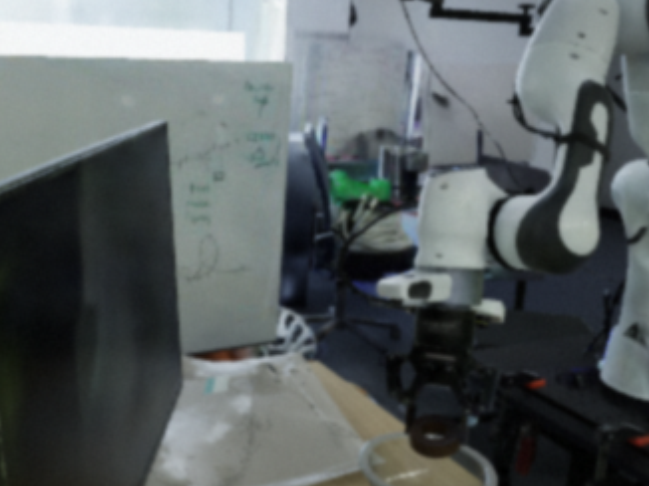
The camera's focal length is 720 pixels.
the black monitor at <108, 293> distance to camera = 58.9 cm.
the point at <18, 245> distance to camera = 40.0 cm.
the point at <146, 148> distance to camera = 74.0 cm.
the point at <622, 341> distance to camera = 131.8 cm.
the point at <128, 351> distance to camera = 65.4 cm.
